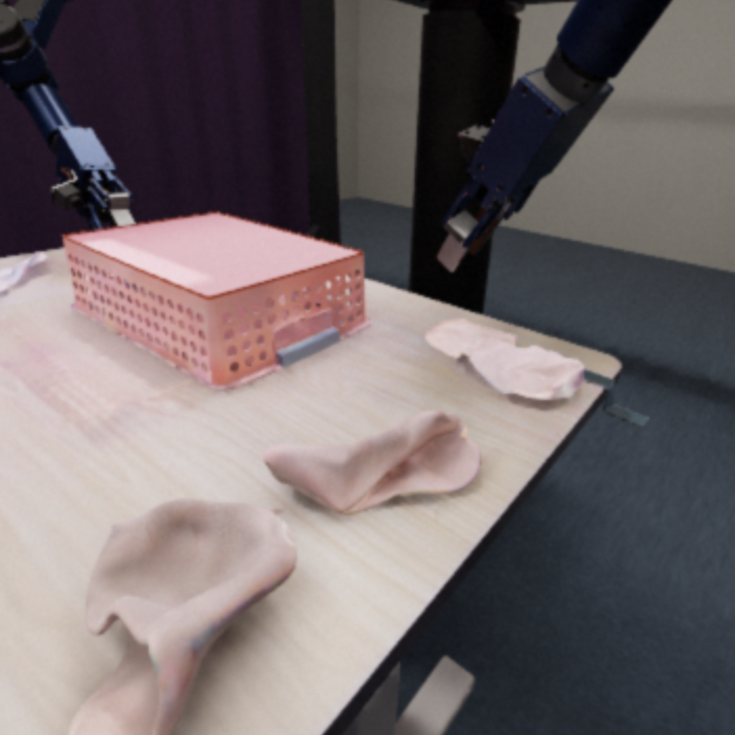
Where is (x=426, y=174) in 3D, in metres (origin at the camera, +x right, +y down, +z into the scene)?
(0.106, -0.340, 0.831)

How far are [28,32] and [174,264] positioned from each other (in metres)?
0.506

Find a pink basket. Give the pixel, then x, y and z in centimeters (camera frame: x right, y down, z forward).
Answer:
(218,262), at (-14.2, -10.4, 48.5)

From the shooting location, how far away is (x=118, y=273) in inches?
19.22

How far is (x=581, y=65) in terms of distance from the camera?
0.290 metres

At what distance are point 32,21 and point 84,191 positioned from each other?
26.5 centimetres

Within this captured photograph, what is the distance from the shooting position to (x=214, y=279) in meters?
0.443

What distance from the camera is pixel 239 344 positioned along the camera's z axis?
0.436m

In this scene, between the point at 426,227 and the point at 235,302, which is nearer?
the point at 235,302

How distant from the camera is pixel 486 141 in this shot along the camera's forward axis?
1.142 ft

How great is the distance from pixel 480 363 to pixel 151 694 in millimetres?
341

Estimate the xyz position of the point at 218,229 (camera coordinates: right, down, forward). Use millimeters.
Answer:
(-177, -170, 601)

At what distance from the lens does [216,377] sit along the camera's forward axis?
433 mm

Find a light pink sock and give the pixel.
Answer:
(434, 447)

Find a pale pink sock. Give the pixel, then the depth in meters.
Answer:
(507, 367), 0.443 meters

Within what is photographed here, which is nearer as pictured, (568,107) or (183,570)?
(183,570)

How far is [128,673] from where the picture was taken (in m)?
0.216

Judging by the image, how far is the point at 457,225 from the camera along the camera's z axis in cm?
41.4

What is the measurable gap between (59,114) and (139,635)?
2.475 ft

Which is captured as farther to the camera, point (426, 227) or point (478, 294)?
point (478, 294)
